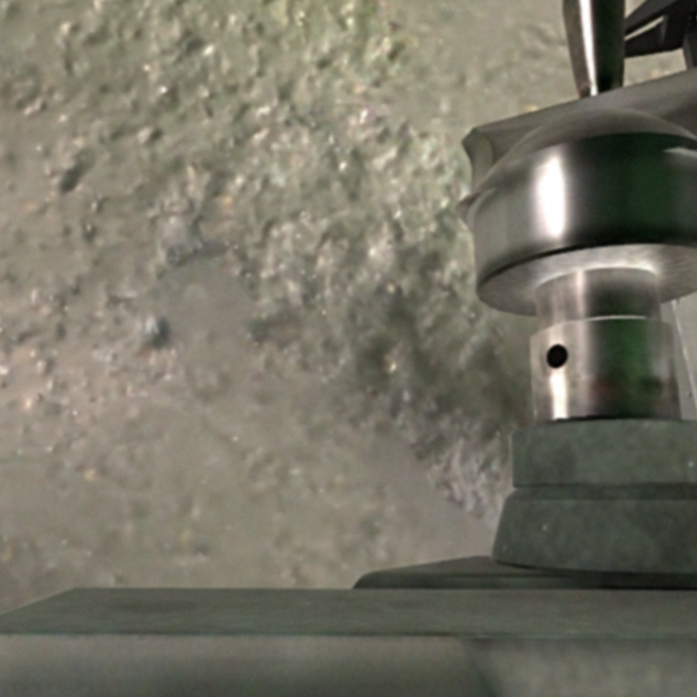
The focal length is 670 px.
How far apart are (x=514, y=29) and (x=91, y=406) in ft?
3.31

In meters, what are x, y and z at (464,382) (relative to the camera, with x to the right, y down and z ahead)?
(0.189, 0.058, 1.118)

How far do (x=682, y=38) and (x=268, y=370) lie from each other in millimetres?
743

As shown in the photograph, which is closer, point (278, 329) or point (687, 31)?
point (687, 31)

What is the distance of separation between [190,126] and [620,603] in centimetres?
121.1

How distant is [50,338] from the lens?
1094mm

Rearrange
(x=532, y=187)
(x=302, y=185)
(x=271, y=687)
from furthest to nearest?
(x=302, y=185), (x=532, y=187), (x=271, y=687)

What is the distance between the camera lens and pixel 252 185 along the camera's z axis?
3.859 ft

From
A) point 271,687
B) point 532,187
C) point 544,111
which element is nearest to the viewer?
point 271,687

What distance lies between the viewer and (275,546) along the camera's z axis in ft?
3.41

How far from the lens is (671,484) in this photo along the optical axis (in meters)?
0.14

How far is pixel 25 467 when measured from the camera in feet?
3.42

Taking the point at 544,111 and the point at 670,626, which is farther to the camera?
the point at 544,111

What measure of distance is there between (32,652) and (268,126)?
1.21m

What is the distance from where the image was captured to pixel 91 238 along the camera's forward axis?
1.14 metres

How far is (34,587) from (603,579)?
1.07 meters

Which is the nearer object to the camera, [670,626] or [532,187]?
[670,626]

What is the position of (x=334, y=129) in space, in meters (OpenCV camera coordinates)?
(-0.028, -0.387, 1.209)

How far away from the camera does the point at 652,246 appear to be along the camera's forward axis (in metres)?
0.15

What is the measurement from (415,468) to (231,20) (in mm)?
875

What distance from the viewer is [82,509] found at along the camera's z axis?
103.4 centimetres

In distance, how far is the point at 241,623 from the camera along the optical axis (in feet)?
0.30

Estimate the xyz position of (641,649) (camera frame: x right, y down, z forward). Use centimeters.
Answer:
(3.7, 3.8, 8.5)
